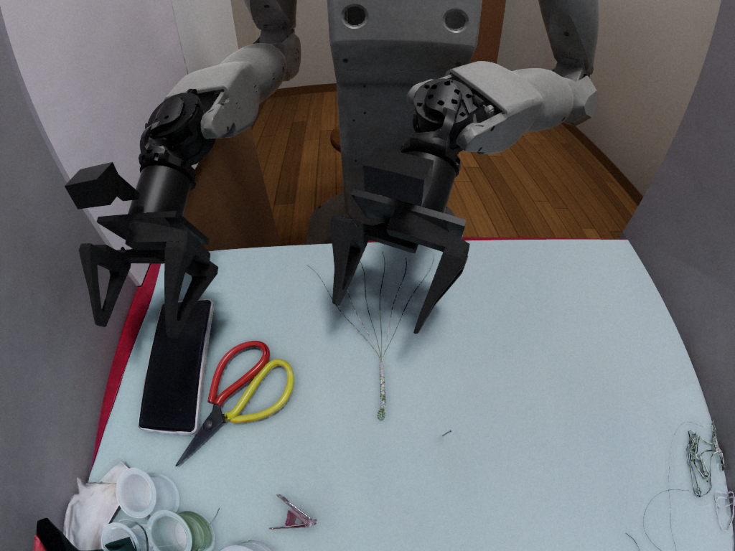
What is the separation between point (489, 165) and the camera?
1.907 m

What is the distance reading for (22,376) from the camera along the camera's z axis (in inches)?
7.00

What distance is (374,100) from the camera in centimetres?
45.0

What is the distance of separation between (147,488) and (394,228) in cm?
35.8

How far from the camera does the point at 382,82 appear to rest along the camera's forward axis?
1.391ft

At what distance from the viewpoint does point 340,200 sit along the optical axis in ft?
3.354

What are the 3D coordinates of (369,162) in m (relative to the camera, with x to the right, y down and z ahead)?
(0.001, -0.075, 0.210)

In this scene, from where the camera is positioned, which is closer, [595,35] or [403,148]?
[403,148]

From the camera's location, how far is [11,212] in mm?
176

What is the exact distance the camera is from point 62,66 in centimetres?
20.0

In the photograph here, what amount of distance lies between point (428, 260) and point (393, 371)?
0.161 m

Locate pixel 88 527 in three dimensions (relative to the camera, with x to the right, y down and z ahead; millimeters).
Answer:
(-289, 261, 182)

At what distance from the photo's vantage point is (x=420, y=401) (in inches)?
12.21

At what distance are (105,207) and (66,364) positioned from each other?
0.197m

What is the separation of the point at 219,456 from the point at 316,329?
0.174 meters

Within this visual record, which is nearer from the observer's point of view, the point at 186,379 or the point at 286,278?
the point at 186,379

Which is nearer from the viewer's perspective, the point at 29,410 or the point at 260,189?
the point at 29,410

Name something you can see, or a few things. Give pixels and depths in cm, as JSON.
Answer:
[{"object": "black phone", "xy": [174, 412], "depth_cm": 28.5}, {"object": "pink binder clip", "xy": [304, 519], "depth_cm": 22.4}, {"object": "empty white spool", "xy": [151, 492], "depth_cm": 20.3}]
